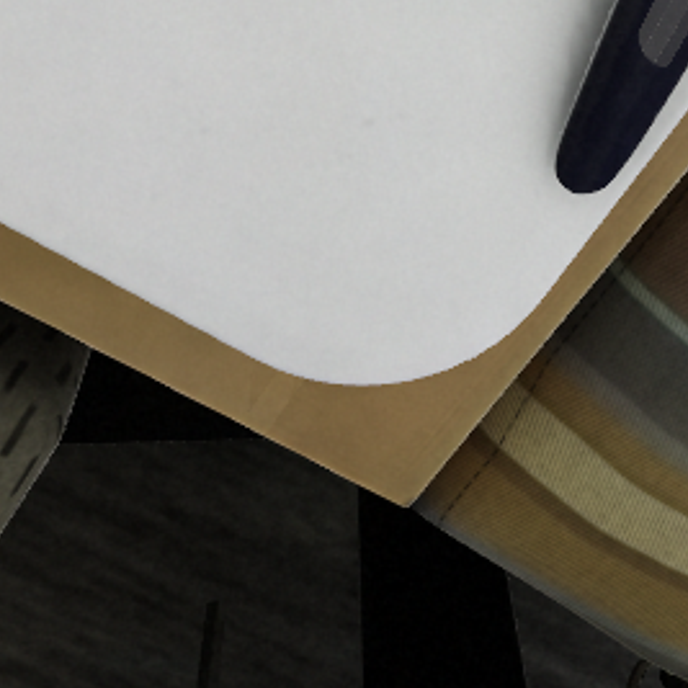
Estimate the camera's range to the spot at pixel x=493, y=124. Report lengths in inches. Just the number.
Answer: 10.9
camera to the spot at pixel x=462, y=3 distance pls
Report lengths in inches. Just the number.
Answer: 10.4
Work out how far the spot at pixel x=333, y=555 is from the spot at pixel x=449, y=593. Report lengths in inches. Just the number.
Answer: 17.3
